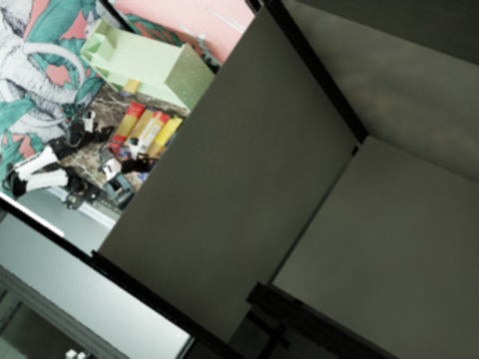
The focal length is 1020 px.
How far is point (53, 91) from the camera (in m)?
4.68
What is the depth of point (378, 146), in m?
3.99
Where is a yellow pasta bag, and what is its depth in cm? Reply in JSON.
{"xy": [157, 147], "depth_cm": 444.3}
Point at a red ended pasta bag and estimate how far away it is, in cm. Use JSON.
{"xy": [133, 116], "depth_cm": 460.0}
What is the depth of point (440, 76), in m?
3.10
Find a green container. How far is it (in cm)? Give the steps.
Position in the image: (101, 50)
Endpoints: (89, 40), (111, 54)
Apparent span = √((111 − 89)² + (54 − 40)²) = 26 px
Actual span ≈ 11.5 cm
Distance from the camera = focal length × actual span ÷ apparent span = 1020 × 11.5 ÷ 26 = 451.2 cm
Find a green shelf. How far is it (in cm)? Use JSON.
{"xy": [182, 78], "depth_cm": 425.1}
